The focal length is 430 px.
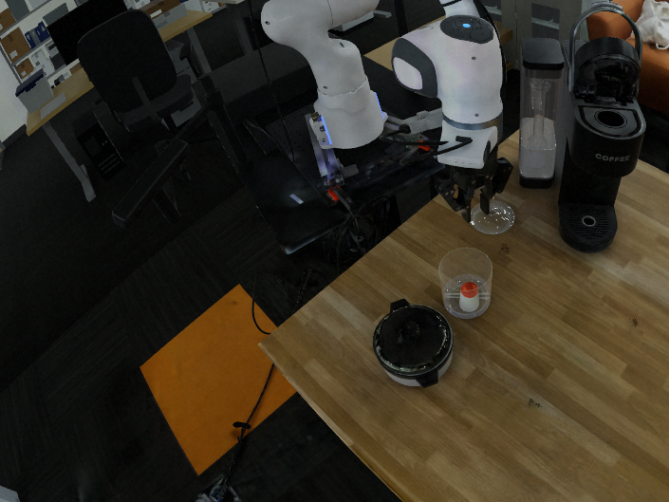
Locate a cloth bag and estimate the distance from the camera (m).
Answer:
(652, 36), 1.659 m

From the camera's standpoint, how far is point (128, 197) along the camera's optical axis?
59.6 cm

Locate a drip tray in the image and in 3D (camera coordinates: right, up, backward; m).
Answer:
(600, 228), at (0.506, 0.045, -0.720)

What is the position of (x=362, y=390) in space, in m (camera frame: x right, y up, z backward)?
(0.042, -0.230, -0.690)

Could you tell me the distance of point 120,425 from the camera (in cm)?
161.4

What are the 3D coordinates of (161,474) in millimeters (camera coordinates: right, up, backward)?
(-685, -844, -1430)

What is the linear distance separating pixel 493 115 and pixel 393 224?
2.269 ft

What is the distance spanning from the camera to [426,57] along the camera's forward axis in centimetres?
52.8

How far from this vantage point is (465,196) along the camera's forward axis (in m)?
0.69

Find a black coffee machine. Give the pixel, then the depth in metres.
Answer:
(612, 83), 0.557 metres

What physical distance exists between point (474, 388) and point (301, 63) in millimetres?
1149

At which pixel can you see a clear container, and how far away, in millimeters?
[466,258], 719 millimeters

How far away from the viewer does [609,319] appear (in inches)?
24.91

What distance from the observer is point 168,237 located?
2309mm

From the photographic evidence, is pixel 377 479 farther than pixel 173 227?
No

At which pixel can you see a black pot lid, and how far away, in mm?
(399,334), 657 mm

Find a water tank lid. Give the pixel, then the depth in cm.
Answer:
(550, 60), 64.3 cm

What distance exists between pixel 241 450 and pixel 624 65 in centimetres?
156.5

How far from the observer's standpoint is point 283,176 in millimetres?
1099

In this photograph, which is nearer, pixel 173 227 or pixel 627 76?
pixel 627 76

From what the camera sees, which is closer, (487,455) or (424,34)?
(424,34)

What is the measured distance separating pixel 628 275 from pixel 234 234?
1827mm

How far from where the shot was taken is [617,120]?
1.864 feet
